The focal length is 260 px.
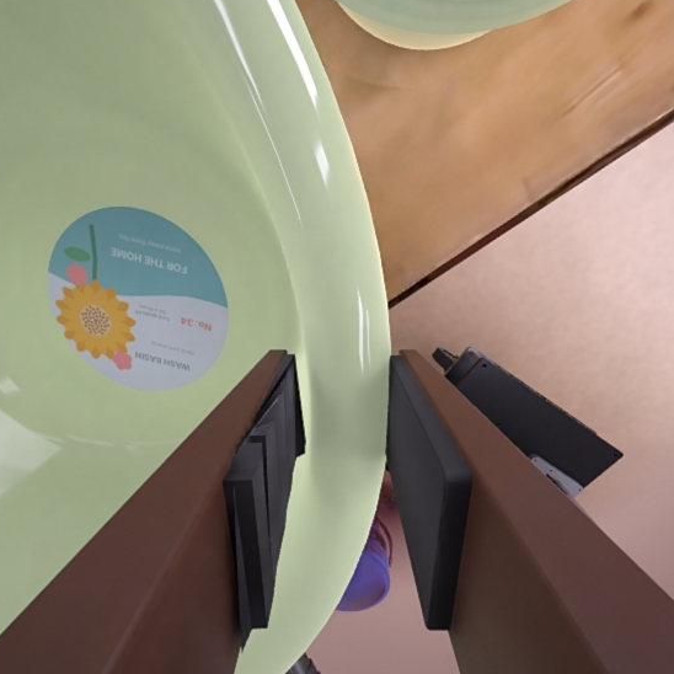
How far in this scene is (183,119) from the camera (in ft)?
0.43

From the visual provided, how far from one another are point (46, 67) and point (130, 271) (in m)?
0.11

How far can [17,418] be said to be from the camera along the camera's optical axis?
0.21 metres

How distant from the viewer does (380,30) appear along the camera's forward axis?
8.74 inches

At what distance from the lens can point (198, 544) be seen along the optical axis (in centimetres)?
2.5

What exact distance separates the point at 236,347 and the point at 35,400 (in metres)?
0.17

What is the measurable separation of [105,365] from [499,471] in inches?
10.92

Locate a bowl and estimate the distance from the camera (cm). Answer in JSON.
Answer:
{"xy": [376, 19], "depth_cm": 16.7}

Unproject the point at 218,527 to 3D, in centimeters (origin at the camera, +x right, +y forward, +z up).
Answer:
(-1.2, 2.9, -1.9)

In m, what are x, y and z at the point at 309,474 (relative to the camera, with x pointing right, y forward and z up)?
(-0.007, 0.076, -0.037)

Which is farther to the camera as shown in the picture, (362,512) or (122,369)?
(122,369)

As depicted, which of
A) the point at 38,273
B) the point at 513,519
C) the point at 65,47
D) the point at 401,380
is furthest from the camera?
the point at 38,273

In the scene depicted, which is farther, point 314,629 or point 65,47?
point 65,47

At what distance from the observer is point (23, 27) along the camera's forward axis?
0.11 metres

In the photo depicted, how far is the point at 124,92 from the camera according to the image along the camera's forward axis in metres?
0.13

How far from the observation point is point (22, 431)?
0.21m

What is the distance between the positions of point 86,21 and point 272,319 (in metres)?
0.15

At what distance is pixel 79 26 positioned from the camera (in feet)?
0.32
